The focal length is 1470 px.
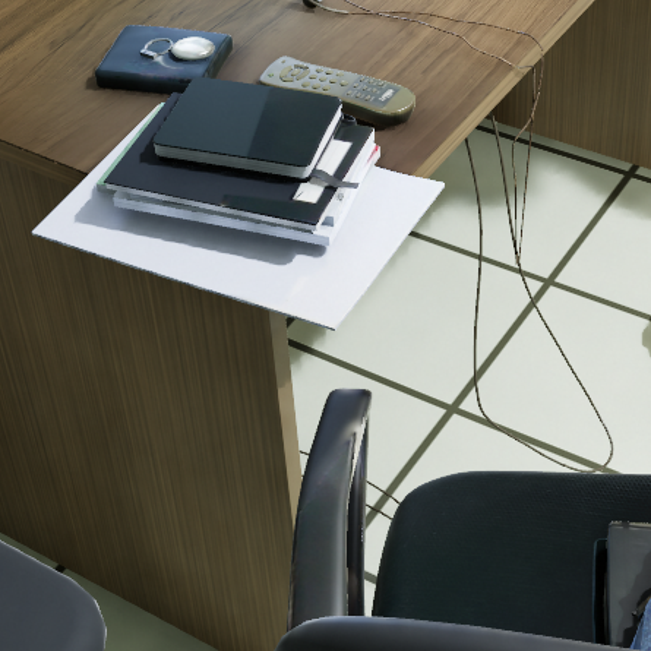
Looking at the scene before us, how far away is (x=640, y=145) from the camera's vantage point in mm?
2474

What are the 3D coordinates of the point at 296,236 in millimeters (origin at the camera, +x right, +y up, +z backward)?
(-25, 76, -1242)

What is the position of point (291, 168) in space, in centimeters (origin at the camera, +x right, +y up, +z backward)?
(-2.9, 13.3, -124.4)

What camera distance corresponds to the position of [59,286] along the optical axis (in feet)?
5.024

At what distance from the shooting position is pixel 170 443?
5.261 ft

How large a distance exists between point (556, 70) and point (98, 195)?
133.3 cm

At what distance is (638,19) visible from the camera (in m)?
2.318

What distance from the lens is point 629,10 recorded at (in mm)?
2317

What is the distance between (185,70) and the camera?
1.434 m

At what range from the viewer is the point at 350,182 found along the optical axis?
1244mm

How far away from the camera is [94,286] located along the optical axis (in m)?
1.493

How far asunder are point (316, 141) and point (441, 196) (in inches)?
48.51
